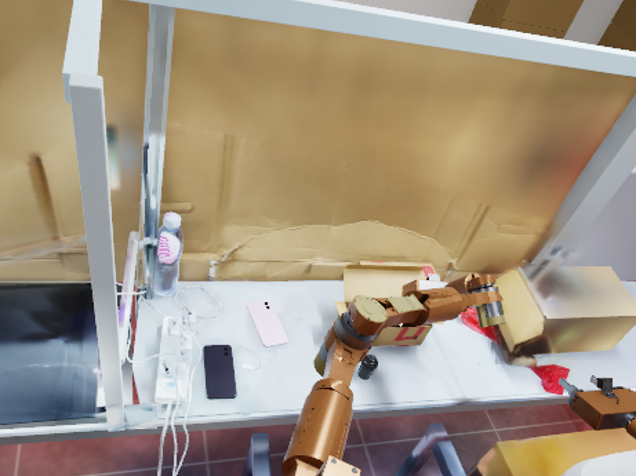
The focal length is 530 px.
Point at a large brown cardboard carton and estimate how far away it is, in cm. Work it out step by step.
Location: (582, 311)
Opposite edges: (569, 266), (569, 351)
Apparent size = 351 - 266 = 85 px
True size ~ 24.2 cm
Depth = focal length * true size / apparent size = 530 * 24.2 / 85 = 150.9 cm
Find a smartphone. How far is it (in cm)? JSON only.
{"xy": [271, 330], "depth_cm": 129.2}
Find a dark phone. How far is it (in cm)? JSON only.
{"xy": [225, 389], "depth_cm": 114.9}
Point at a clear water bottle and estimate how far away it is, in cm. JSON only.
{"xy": [169, 283], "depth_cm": 126.3}
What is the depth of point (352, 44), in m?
1.026
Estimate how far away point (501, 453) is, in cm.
150.4
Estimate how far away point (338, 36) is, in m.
1.008
